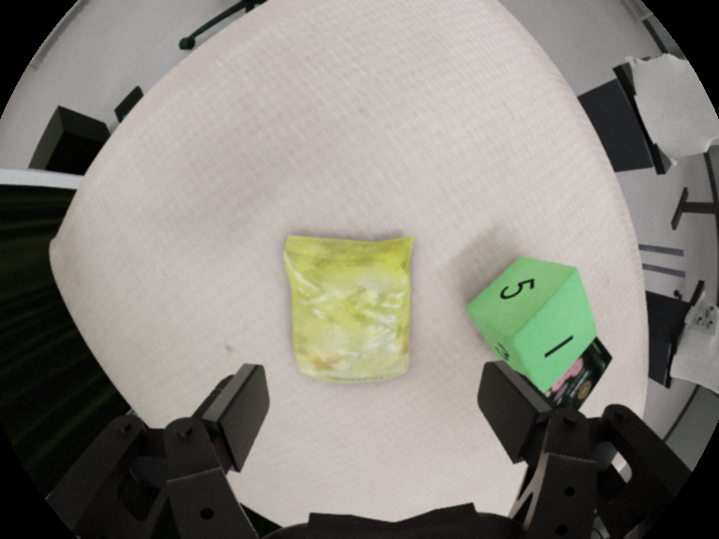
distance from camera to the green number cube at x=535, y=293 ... 15 centimetres
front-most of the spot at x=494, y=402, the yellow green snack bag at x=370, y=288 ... The spot at x=494, y=402
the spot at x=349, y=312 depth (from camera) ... 18 centimetres
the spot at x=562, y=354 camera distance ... 14 centimetres
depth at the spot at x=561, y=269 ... 14 centimetres
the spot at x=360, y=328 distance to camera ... 18 centimetres
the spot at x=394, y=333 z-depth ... 18 centimetres
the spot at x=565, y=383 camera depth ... 19 centimetres
